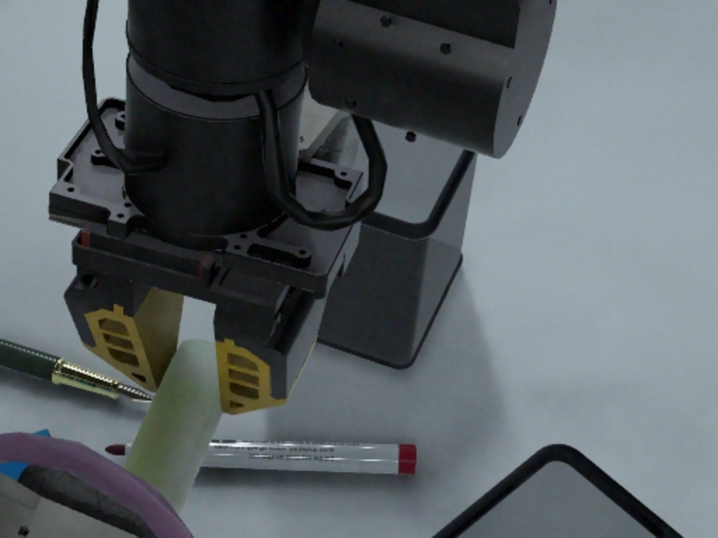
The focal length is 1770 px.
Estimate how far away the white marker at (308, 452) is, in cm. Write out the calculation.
Real size ~ 1.2 cm
Edges: (308, 470), (309, 441)
Size in the image = sqrt((309 - 308)**2 + (470 - 441)**2) = 29 px
Distance = focal length * real size / size in the image = 1770 * 1.2 / 29 = 73.2 cm
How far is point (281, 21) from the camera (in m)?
0.527
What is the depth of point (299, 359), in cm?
61.8
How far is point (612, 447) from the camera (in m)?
0.769
